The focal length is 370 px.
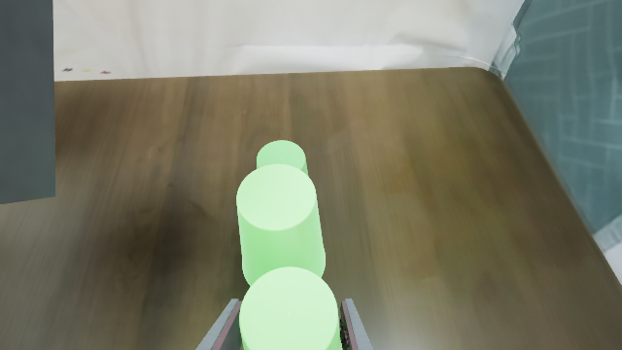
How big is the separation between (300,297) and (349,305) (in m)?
0.030

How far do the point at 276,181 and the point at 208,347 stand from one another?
91mm

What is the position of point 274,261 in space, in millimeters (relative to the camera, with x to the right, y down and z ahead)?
(-21, 48, 207)

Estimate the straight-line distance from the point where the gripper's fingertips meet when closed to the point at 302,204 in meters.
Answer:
0.059

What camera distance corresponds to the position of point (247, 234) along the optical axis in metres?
0.198

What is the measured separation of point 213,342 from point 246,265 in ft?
0.309

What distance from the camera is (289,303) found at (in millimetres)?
160

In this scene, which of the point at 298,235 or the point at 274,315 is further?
the point at 298,235

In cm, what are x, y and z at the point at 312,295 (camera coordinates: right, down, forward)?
(0.1, 5.3, 16.2)

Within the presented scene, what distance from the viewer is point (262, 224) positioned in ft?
0.608

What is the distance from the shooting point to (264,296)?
6.38 inches

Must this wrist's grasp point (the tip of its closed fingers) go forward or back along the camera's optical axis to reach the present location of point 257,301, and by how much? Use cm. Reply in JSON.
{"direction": "back", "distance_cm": 2.7}

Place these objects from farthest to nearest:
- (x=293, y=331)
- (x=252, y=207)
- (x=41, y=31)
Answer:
(x=252, y=207), (x=293, y=331), (x=41, y=31)

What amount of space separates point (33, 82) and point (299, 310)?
0.135m

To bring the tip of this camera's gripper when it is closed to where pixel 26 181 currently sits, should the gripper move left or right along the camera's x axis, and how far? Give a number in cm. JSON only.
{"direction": "left", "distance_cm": 2.6}

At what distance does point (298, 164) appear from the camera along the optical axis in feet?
1.032

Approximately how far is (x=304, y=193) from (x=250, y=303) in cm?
6.3

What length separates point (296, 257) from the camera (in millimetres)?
208

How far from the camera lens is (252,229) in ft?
0.621

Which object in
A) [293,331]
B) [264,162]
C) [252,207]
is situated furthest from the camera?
[264,162]

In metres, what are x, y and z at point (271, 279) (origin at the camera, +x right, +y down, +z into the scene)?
(-0.018, 0.047, 0.166)

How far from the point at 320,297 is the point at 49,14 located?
0.141m

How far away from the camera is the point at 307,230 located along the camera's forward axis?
19.7cm

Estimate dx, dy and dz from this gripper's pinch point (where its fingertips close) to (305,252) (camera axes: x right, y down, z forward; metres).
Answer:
(0.007, -0.029, 0.023)

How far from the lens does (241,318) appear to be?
6.14 inches

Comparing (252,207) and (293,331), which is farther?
(252,207)
